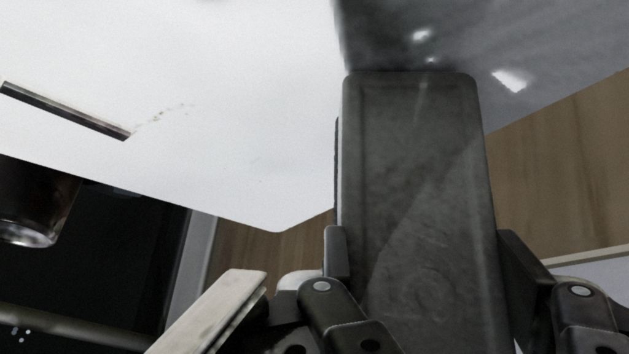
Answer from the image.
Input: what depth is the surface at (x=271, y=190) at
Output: Roughly 30.6 cm
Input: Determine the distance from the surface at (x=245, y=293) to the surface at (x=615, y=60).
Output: Roughly 16.5 cm
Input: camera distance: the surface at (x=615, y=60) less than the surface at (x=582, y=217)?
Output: Yes
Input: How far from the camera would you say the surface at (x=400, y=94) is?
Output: Roughly 18.5 cm
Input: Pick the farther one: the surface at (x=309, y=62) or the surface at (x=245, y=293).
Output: The surface at (x=309, y=62)
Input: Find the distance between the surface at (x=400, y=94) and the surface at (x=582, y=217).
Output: Roughly 38.3 cm
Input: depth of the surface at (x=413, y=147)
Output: Roughly 17.5 cm
